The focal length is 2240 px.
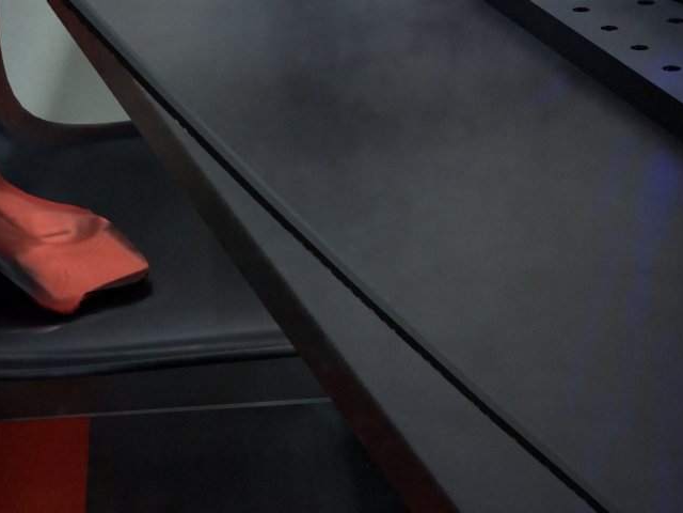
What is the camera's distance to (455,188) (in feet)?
2.222

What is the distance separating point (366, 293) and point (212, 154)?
4.2cm

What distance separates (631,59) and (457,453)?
0.890 ft

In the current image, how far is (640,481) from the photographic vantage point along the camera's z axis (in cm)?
50.1

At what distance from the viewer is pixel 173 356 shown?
1.307 meters

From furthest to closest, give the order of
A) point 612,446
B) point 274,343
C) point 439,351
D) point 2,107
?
point 2,107, point 274,343, point 612,446, point 439,351

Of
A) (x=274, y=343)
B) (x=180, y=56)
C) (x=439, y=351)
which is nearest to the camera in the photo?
(x=439, y=351)

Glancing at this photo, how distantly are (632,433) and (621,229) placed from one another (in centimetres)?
13.0

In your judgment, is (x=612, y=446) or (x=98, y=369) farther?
(x=98, y=369)

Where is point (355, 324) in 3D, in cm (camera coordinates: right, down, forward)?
(0.4, 1.8, 58.5)

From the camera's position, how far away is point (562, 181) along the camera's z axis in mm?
681

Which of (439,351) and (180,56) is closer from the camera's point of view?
(439,351)

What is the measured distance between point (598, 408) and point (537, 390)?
0.017 m

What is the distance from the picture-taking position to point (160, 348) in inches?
51.86

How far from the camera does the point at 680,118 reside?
2.335 ft

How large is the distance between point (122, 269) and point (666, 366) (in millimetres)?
934

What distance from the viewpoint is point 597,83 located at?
2.525 ft

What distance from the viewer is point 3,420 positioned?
90.90 inches

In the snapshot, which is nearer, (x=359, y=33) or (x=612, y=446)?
(x=612, y=446)

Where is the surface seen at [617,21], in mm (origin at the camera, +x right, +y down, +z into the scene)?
(98, -83, 794)

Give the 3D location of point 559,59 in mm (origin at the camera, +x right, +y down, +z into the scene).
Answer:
(77, -70, 797)

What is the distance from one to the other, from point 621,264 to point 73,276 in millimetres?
873

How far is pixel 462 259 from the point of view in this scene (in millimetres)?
625
